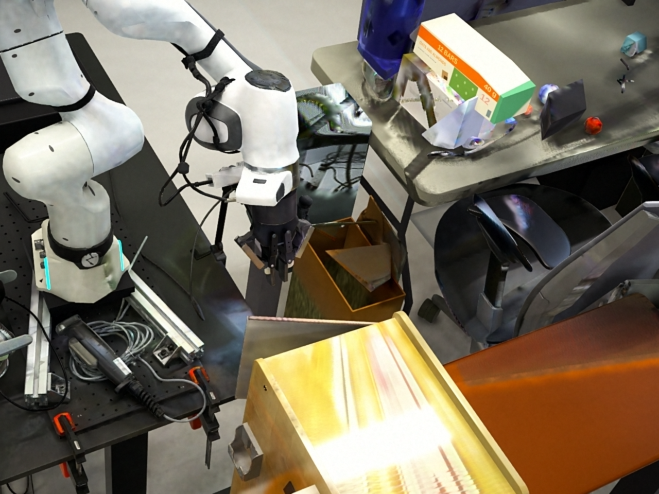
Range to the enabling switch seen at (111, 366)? 1.75 m
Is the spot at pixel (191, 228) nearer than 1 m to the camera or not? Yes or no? no
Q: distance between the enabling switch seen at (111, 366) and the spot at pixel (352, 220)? 0.90 m
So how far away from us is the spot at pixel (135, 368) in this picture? 1.81 m
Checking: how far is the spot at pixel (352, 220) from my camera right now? 2.47 m
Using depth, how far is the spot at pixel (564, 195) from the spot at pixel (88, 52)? 1.38 m
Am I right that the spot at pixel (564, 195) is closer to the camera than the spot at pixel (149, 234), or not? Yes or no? no
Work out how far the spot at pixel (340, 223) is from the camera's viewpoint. 2.36 m
